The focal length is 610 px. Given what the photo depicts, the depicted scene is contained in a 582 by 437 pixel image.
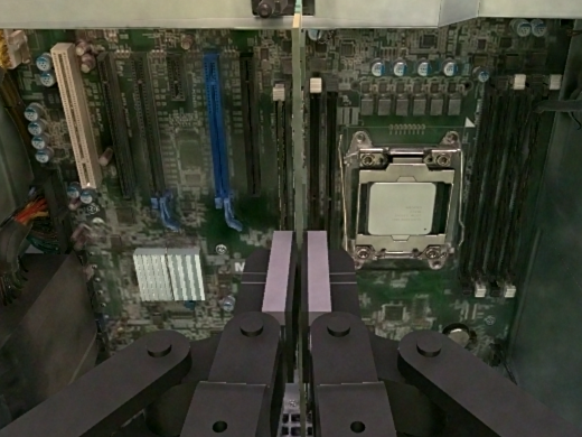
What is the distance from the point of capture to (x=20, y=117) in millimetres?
368

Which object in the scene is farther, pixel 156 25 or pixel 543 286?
pixel 543 286

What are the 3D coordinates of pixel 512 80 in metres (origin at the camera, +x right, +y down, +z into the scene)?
(0.125, -0.078, 0.340)

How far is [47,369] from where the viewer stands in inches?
13.97

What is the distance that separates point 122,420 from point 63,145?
304mm

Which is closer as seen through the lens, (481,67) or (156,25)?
(156,25)

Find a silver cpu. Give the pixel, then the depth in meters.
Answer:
(399,214), 0.391 meters

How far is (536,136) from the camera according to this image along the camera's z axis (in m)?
0.364

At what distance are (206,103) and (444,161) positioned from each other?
150 mm

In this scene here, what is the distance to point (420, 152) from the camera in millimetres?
368

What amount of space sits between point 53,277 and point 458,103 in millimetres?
261

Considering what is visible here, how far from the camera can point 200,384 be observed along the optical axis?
0.351ft

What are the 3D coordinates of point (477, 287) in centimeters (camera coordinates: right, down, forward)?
(12.7, 4.7, 40.7)

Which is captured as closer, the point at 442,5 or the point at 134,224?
the point at 442,5

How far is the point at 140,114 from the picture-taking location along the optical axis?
1.179ft

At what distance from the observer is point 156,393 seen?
11.6 cm

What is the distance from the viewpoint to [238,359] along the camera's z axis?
4.69 inches

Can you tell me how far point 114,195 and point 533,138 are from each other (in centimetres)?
26.7
